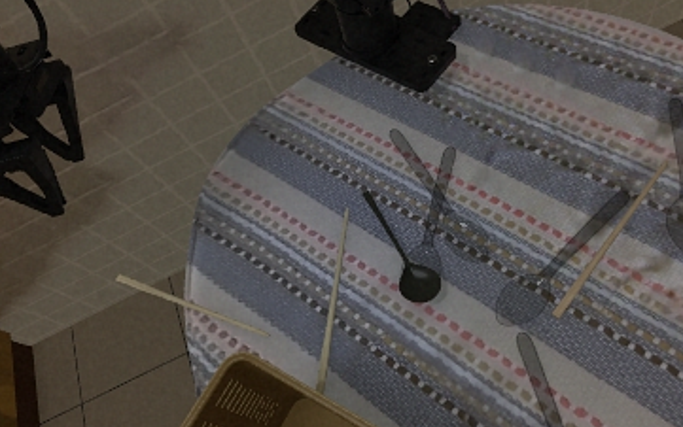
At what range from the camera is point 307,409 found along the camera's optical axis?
18.20 inches

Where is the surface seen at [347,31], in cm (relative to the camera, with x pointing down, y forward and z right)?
(-20.0, 59.1, 0.7)

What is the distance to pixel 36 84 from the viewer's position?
38.8 cm

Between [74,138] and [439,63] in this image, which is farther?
[439,63]

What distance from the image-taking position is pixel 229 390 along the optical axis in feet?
1.179

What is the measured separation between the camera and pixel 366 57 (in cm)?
61.0

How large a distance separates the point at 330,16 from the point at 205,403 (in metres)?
0.491

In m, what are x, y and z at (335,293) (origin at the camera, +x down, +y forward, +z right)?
(0.078, 0.511, -0.005)

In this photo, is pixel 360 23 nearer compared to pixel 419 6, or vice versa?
pixel 360 23

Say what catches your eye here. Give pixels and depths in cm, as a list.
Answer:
- clear plastic spoon (517, 297): 47.4 cm

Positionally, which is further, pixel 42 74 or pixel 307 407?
pixel 307 407

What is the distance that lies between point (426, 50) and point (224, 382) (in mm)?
423

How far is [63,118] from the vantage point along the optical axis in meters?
0.441

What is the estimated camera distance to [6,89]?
369mm

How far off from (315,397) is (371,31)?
408 mm

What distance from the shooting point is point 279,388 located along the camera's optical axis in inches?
16.62

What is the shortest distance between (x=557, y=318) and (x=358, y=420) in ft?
0.768

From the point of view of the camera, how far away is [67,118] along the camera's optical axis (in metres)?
0.442
